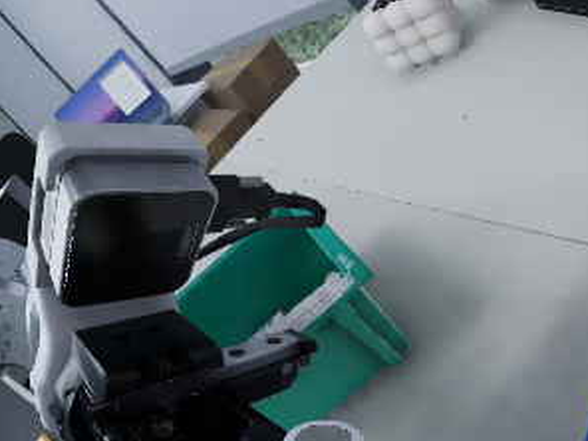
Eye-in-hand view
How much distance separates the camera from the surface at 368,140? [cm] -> Approx. 47.6cm.
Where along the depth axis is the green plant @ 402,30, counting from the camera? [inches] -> Approx. 18.5in.
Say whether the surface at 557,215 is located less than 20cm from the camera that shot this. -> No.
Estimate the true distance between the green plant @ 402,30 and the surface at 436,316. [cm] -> Approx. 32.0cm.
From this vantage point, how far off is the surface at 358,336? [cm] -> Approx. 25.3cm.
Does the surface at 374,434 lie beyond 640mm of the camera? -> No.
